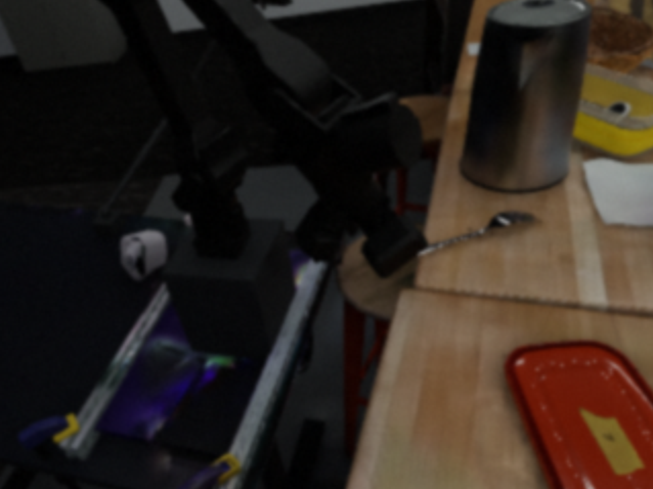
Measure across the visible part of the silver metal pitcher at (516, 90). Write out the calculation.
Real size ≈ 13.3 cm
Endpoints: (473, 84), (579, 101)
Size in the image = √((579 - 473)² + (101 - 84)²) = 107 px
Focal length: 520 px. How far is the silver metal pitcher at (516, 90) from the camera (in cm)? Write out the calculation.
Distance = focal length · real size / size in the image = 520 · 13.3 / 107 = 64.6 cm
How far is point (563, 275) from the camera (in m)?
0.60
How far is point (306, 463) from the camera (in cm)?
140.6
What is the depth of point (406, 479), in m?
0.45
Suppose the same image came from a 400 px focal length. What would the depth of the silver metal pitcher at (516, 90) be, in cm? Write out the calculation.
Distance = focal length · real size / size in the image = 400 · 13.3 / 107 = 49.7 cm
